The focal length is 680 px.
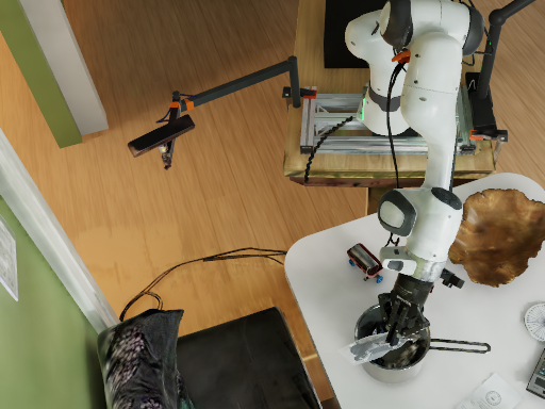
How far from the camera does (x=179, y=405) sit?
1.80m

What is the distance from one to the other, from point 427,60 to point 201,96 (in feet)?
2.63

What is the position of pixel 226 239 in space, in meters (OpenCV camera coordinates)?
(-0.191, 0.143, 2.812)

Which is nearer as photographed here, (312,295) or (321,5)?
(312,295)

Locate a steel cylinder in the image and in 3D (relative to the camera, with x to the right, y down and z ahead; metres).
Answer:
(374, 265), at (0.259, 0.156, 1.737)

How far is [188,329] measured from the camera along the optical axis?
257.1 centimetres

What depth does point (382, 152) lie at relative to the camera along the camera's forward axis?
2.01 m

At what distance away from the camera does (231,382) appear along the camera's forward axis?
1865 mm

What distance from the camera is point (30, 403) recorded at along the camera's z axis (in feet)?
4.20

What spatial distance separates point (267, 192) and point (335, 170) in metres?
0.97

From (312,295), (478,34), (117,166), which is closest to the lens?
(478,34)

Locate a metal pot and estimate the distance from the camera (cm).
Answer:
[411, 367], 153.2 cm

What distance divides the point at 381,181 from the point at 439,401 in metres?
0.70

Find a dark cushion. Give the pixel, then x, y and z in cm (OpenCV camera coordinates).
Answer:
(130, 357), at (-35.3, 38.0, 169.7)

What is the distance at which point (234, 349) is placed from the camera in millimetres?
1925

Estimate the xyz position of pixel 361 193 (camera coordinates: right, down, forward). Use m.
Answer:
(0.376, -0.047, 2.889)

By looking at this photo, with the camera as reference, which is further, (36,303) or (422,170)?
(422,170)

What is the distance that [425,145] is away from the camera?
1.98 meters

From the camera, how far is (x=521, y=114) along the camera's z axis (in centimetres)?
307.7

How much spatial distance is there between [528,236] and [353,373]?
1.948 ft
